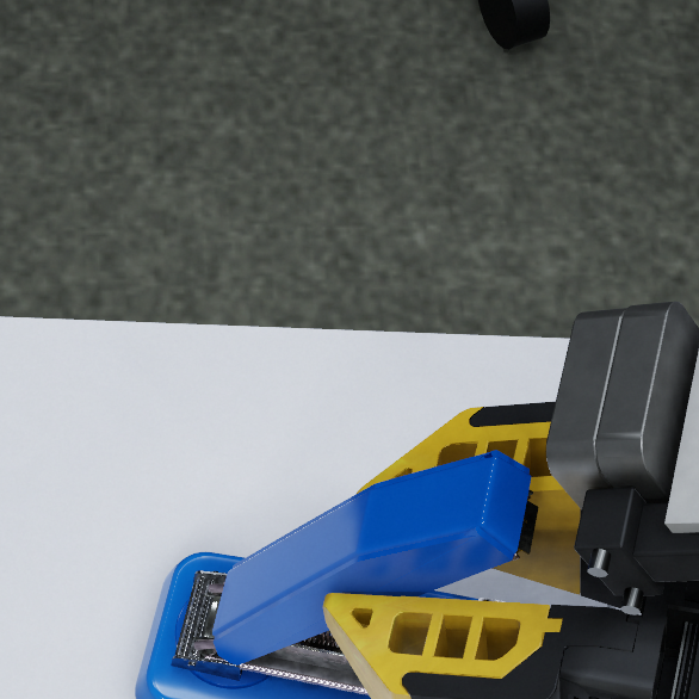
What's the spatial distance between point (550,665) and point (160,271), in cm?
96 cm

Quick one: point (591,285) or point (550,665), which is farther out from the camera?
point (591,285)

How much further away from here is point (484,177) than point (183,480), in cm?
86 cm

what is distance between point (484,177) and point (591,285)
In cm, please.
10 cm

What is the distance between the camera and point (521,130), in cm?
156 cm

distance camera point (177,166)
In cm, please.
153 cm

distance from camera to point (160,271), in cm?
149 cm

